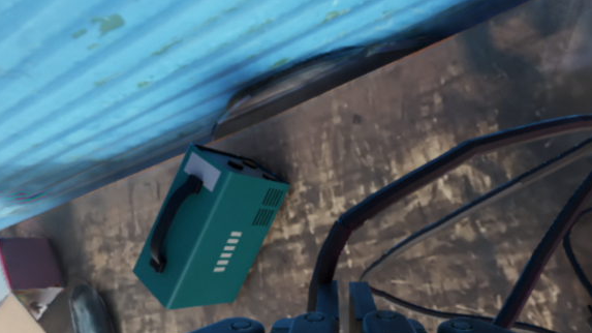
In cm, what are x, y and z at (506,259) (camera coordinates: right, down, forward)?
(26.2, 11.5, 55.5)

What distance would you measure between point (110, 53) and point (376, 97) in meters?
0.42

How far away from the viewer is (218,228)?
682mm

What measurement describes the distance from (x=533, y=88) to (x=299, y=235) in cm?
40.6

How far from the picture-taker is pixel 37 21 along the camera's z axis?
0.63 metres

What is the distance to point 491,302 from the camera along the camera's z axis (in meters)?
0.56

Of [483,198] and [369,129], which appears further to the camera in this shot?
[369,129]

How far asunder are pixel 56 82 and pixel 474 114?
0.67 metres

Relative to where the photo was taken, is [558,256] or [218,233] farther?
[218,233]

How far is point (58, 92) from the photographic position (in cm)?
82.3

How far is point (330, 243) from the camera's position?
0.517 feet

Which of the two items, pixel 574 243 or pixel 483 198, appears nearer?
pixel 483 198

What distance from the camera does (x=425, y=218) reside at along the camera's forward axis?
625 millimetres

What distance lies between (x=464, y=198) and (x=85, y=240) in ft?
2.88

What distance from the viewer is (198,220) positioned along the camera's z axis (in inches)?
26.42

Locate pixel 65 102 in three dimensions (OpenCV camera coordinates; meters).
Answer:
(-0.417, -0.116, 0.862)

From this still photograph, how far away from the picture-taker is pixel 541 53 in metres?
0.57

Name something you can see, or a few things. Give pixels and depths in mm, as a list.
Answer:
- green welding machine (205, 237): 670 mm
- dark cylinder (90, 307): 974 mm
